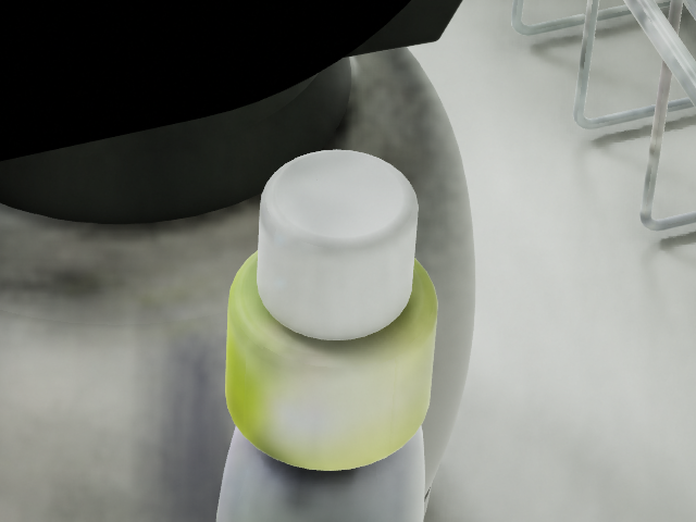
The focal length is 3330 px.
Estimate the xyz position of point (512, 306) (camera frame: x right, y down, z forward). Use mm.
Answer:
(44, 12, 890)

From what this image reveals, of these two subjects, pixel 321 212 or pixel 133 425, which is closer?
pixel 321 212

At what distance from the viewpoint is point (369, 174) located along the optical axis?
59.1 cm

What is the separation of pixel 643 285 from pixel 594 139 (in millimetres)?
61

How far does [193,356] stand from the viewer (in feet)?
2.328

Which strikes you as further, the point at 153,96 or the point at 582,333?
the point at 582,333

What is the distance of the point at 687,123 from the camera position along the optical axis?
3.114ft

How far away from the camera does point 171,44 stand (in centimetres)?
40.3

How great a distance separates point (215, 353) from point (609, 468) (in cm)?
16.9

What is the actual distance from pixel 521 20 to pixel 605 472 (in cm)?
17.3

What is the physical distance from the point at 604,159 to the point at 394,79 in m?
0.188

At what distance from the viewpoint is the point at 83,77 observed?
1.317 ft

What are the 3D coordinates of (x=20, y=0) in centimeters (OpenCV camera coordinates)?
(-3.8, -3.0, 39.0)

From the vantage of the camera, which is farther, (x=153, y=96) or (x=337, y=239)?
(x=337, y=239)

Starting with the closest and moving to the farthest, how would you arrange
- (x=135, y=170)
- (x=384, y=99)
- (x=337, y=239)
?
1. (x=337, y=239)
2. (x=135, y=170)
3. (x=384, y=99)

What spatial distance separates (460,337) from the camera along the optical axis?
77.0 centimetres

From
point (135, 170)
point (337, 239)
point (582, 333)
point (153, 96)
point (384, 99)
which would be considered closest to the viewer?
point (153, 96)

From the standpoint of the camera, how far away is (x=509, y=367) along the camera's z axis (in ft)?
2.864

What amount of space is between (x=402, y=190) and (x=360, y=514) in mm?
63

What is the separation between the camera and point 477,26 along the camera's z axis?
0.978m

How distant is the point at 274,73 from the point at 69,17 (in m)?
0.030

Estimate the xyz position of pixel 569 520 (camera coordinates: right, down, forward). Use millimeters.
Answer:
(55, 65, 833)

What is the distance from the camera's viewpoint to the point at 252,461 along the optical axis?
611mm
